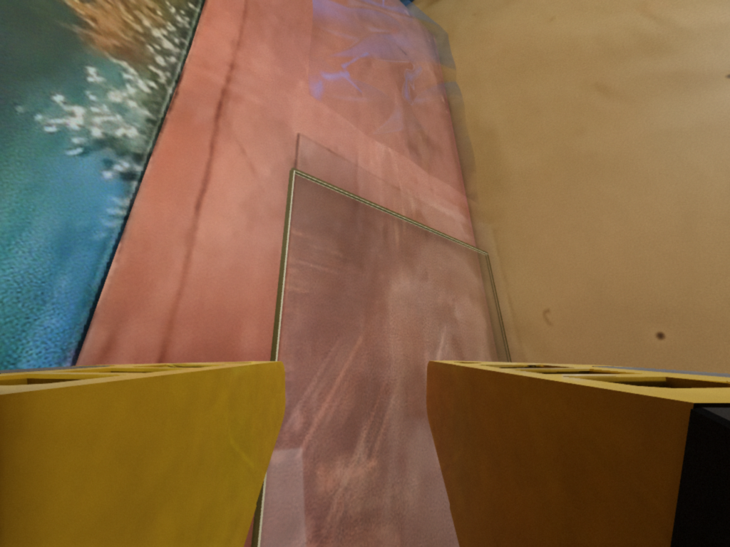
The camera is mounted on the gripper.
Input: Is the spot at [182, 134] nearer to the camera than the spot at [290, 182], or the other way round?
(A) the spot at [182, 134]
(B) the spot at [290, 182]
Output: (A)
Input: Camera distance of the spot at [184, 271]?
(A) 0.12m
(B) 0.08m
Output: (A)
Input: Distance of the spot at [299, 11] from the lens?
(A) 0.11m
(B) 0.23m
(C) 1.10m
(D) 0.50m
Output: (B)
